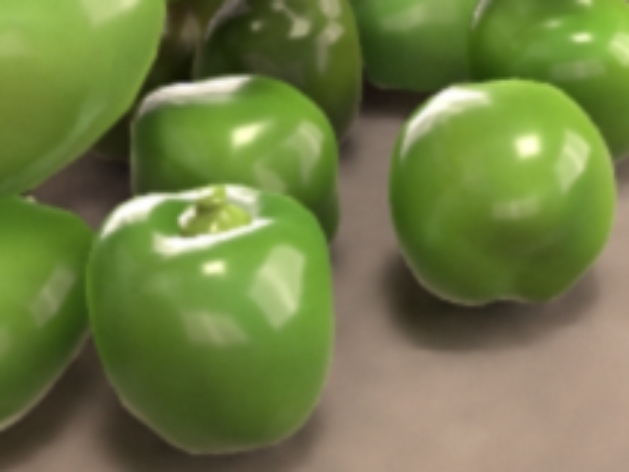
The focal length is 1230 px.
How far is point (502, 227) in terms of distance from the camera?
1.155 feet

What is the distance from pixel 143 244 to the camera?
1.082ft

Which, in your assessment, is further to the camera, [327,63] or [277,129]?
[327,63]

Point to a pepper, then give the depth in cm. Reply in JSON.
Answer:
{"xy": [7, 60], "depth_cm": 32.7}

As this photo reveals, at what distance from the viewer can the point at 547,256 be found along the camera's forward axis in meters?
0.366

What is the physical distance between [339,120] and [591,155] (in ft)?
0.426

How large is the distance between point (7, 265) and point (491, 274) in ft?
0.460

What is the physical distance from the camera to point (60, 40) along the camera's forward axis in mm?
331

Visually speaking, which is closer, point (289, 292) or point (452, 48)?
point (289, 292)

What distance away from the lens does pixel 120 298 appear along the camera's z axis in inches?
12.94

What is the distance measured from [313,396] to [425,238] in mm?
60

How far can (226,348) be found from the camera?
1.043ft

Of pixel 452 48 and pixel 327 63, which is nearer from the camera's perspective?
pixel 327 63

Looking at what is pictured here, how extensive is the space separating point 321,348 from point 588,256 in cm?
9.0

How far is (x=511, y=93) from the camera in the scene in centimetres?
36.6

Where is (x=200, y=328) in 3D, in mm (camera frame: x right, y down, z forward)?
(-29, 23, 317)

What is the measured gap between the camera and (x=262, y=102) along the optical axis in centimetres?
40.0

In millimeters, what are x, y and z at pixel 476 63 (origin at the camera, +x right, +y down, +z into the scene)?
(57, -60, 428)
